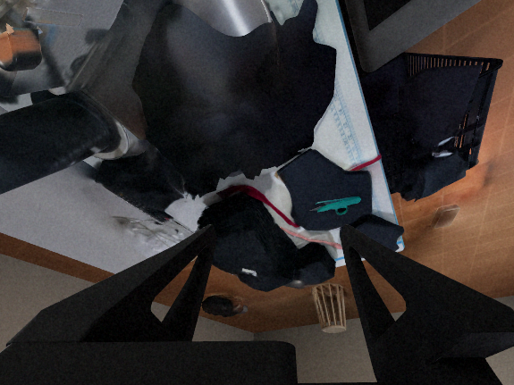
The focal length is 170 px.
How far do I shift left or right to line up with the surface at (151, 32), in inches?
4.6 inches left.
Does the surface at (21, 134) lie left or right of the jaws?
Left.
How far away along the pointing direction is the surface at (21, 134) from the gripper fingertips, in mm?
111 millimeters.
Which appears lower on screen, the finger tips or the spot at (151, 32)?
The finger tips.
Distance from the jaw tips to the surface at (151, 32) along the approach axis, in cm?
13.7 centimeters.
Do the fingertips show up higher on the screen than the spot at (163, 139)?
No.
